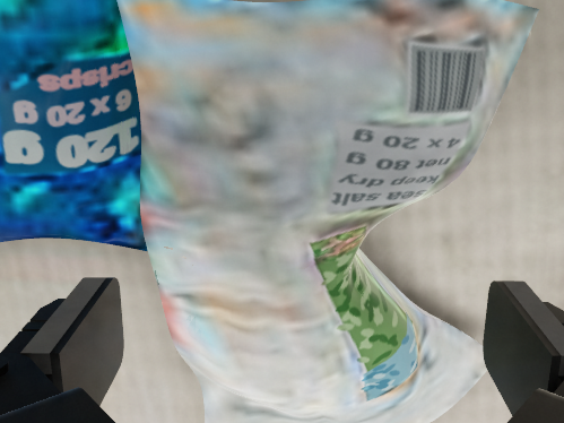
Taking depth into account, what's the distance between the spot at pixel x=263, y=235 and the spot at pixel x=130, y=134? (in mm)
Answer:
69 mm
Which is the closer of the two, the spot at pixel x=263, y=235 or the spot at pixel x=130, y=134?
Answer:
the spot at pixel x=263, y=235
I'm trying to tell which is farther from the camera, the spot at pixel x=307, y=11 or the spot at pixel x=72, y=59.
Answer:
the spot at pixel x=72, y=59
Is the spot at pixel x=18, y=119 or the spot at pixel x=304, y=89 the nearer one?
Answer:
the spot at pixel x=304, y=89
Say the depth of the spot at pixel x=338, y=284. (in mm)
Answer:
186 mm
how far apart the spot at pixel x=304, y=89 and the spot at pixel x=307, y=11
(in mm)
Answer:
18 mm
